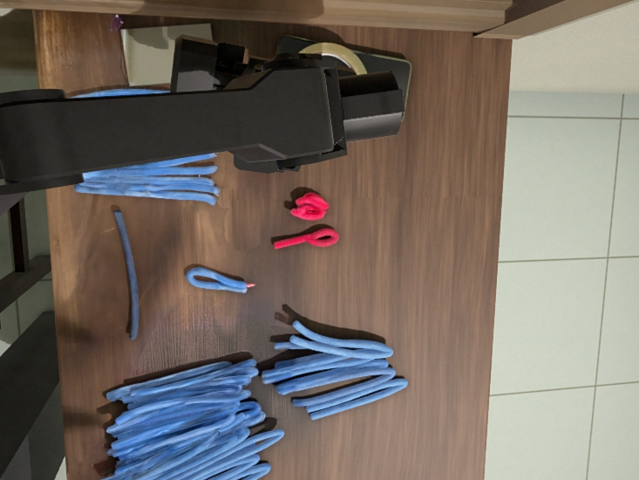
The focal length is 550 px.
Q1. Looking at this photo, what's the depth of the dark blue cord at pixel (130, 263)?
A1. about 64.5 centimeters

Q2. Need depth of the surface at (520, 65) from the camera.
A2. about 105.1 centimeters

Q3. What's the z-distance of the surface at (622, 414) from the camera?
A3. about 177.3 centimeters

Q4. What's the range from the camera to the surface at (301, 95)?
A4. about 38.8 centimeters

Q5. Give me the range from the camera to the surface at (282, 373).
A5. about 69.5 centimeters

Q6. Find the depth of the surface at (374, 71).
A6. about 66.4 centimeters

